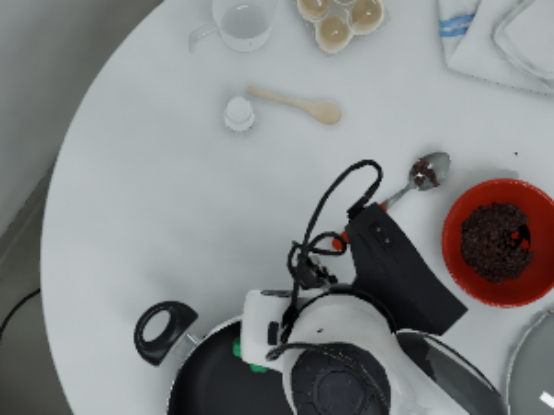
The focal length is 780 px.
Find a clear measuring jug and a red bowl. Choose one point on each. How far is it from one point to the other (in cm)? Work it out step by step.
Clear measuring jug: at (250, 6), depth ≈ 104.4 cm
Red bowl: at (543, 230), depth ≈ 100.9 cm
Offset across the image ≈ 48.5 cm
Depth offset = 104.4 − 100.9 = 3.5 cm
Total distance = √(offset across the image² + depth offset²) = √(48.5² + 3.5²) = 48.6 cm
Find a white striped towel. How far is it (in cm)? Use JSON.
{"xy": [532, 50], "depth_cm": 101.9}
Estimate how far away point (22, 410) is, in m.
1.75
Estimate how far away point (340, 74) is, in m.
1.04
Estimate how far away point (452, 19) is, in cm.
103.3
